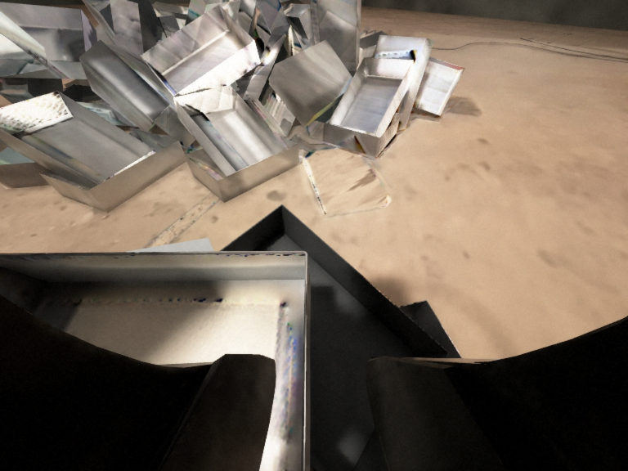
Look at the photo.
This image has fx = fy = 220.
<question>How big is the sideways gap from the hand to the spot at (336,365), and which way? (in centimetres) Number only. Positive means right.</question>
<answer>+2.0</answer>
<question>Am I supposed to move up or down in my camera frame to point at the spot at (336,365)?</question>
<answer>down</answer>
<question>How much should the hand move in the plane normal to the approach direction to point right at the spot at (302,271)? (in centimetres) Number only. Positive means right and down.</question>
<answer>-1.0, -0.2</answer>
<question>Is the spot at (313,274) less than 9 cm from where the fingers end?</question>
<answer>No.</answer>
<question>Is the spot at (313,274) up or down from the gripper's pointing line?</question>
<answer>down</answer>
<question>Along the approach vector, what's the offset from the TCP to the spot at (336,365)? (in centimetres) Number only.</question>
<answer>10.7</answer>
